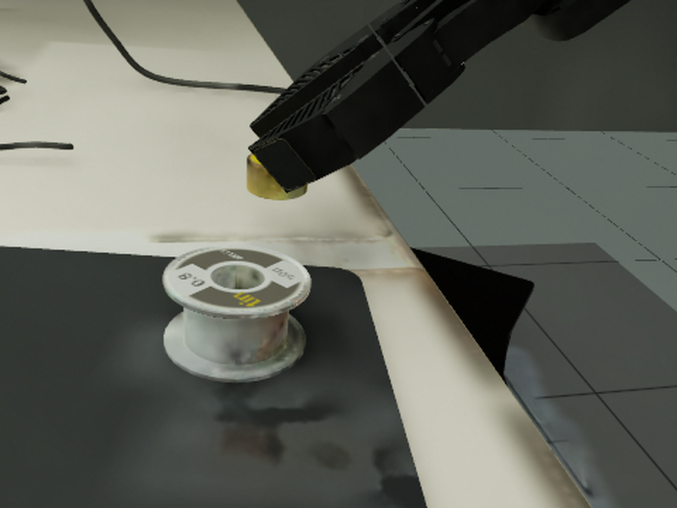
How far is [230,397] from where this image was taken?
252 millimetres

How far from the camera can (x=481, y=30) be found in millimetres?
279

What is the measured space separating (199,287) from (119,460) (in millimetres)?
69

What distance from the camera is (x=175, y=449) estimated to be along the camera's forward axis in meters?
0.227

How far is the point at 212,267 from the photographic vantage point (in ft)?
0.903

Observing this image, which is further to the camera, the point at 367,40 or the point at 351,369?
the point at 367,40

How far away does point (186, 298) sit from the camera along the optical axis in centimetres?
25.2

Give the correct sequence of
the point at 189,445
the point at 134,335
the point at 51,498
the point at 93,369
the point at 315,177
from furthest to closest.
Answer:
the point at 315,177, the point at 134,335, the point at 93,369, the point at 189,445, the point at 51,498

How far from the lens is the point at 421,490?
0.220 meters

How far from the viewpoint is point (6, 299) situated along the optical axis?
0.295m

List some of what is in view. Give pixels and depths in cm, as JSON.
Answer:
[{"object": "small yellow container", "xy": [281, 194], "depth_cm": 32.5}, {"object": "solder wire spool", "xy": [255, 328], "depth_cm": 25.9}]

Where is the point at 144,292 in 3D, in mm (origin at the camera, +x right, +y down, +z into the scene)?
(-87, 17, 310)

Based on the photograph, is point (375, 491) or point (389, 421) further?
point (389, 421)

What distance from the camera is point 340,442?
23.6 cm

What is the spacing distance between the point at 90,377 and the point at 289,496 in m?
0.091

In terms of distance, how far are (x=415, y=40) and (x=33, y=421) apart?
0.650 feet

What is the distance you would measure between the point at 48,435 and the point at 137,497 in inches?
1.66

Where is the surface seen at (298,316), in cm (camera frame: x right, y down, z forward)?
(-1.8, 2.7, 30.3)
